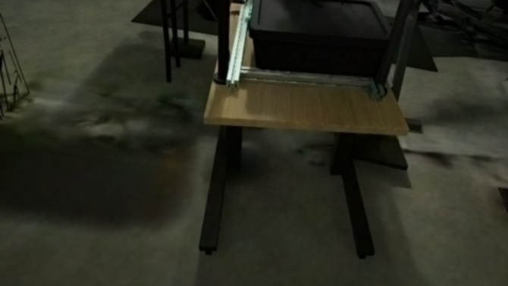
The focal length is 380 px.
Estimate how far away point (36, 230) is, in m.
1.559
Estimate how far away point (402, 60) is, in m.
2.252
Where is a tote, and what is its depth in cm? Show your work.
Location: (340, 45)
Endpoints: (248, 29), (388, 40)
Span in the image = sqrt((388 - 248)^2 + (40 - 29)^2) = 140 px
Actual span: about 43.2 cm
Depth = focal length * actual span / span in the image = 380 * 43.2 / 140 = 117.3 cm
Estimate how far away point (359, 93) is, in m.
1.285
